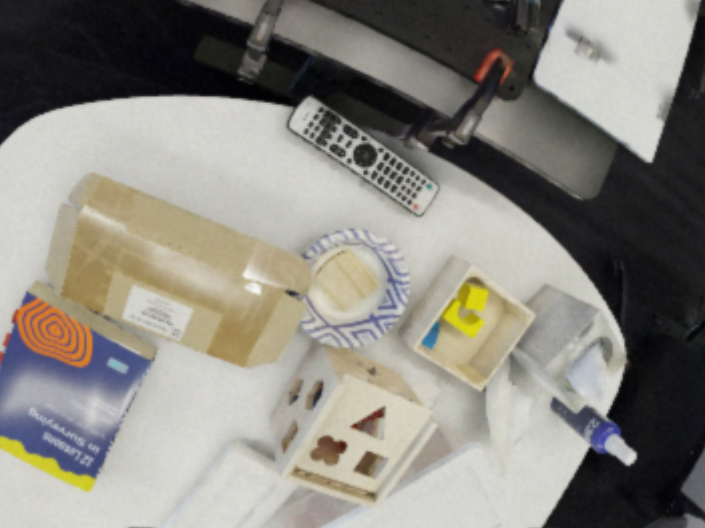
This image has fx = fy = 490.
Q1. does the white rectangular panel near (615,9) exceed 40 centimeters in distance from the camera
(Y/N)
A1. Y.

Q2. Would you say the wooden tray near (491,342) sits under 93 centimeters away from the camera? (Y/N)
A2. Y.

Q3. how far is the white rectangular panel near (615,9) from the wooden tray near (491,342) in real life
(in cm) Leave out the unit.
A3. 48.2

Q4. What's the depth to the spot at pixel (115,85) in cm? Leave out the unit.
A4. 115.6

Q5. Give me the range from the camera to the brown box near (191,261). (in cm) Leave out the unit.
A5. 51.2

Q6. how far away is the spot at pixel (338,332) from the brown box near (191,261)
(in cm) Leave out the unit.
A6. 21.0

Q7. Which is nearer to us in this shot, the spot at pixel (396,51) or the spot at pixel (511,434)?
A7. spot at pixel (396,51)

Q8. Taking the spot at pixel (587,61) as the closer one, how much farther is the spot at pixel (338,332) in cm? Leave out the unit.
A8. 14.6

